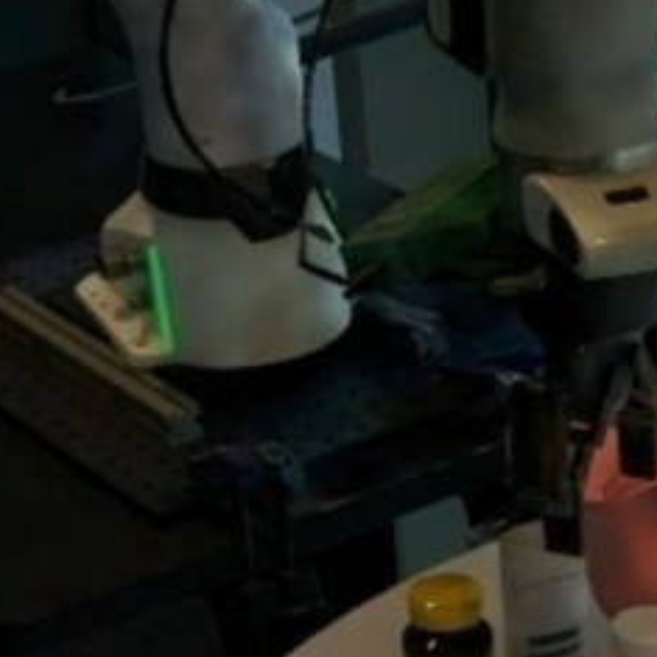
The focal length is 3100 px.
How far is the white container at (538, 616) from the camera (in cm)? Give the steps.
Physical size ~ 4.7 cm
Edge pixels: (503, 656), (587, 653)
Size in the image = sqrt((587 - 503)**2 + (656 - 653)**2) = 84 px
Depth = focal length * physical size / size in the image = 3100 * 4.7 / 84 = 173.5 cm
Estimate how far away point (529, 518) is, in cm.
206.3
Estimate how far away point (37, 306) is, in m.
2.260
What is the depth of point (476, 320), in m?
2.258
